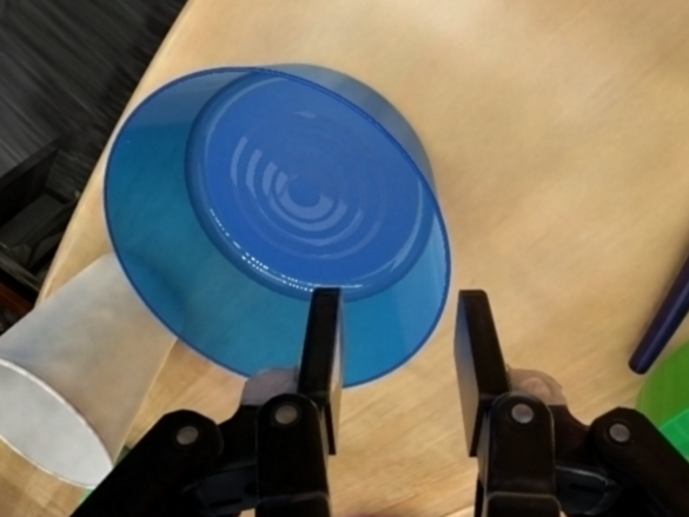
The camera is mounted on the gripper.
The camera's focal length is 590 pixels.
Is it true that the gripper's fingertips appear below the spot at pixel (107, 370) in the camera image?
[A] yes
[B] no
B
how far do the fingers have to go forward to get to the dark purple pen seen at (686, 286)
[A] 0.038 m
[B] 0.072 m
A
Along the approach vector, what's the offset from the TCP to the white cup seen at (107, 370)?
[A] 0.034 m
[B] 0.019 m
A
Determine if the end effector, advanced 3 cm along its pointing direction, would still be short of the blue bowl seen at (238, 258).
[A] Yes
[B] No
A
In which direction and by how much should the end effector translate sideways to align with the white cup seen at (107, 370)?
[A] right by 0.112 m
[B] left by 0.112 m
B
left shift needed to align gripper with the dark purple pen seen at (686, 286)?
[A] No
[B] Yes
A
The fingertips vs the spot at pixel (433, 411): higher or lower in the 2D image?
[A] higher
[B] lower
A
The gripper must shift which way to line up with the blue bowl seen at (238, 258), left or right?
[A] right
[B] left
B
